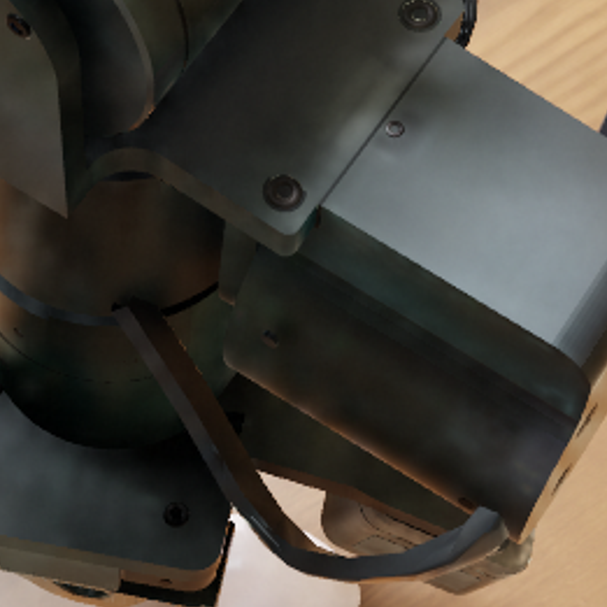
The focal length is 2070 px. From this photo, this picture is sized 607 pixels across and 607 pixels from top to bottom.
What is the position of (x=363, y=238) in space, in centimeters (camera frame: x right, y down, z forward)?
(0.9, -1.0, 31.1)

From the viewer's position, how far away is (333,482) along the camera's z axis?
418 mm

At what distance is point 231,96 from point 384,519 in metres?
0.138

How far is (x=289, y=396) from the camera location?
0.346m

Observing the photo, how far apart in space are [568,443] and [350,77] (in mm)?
66

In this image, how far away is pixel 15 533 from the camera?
1.353ft

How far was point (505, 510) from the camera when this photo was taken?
13.09 inches

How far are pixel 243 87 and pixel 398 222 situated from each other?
3.2cm

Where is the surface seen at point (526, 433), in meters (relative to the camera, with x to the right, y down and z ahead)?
(0.035, 0.020, 0.323)

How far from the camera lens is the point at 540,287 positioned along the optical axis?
308 mm

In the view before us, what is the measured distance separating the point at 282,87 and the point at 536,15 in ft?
1.177

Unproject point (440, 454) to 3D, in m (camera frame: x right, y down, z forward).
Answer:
(0.022, 0.024, 0.332)

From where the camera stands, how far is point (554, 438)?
321 mm

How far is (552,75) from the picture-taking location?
2.146 ft

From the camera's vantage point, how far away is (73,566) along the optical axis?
0.422 metres

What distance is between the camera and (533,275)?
308 mm
